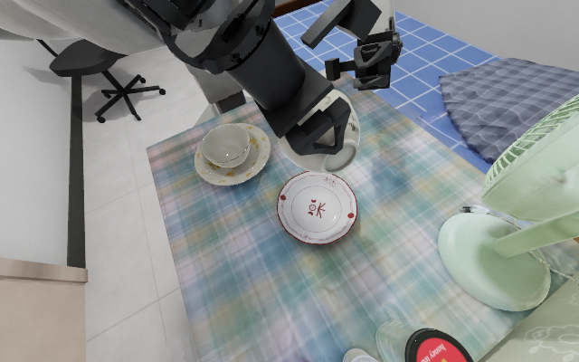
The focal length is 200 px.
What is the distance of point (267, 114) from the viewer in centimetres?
20.7

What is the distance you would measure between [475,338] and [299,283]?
1.029 ft

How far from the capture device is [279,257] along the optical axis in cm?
44.9

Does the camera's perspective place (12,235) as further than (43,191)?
No

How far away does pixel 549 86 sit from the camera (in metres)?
0.883

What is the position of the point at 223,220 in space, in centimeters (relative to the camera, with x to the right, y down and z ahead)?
(-16.2, 9.7, 50.4)

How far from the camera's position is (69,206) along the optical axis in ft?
4.401

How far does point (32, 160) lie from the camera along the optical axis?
1.268 metres

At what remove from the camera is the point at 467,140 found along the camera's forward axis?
2.851 ft

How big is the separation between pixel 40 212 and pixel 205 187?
133.8 cm

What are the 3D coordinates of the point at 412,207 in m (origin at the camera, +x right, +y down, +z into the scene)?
(0.289, 0.062, 0.477)

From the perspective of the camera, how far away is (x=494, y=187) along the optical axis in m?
0.272

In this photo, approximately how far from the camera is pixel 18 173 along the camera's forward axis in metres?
1.153

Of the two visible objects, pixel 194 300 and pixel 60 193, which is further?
pixel 60 193

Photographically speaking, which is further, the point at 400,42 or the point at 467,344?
the point at 400,42

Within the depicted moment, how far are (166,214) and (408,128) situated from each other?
710 millimetres

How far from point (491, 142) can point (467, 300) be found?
761mm
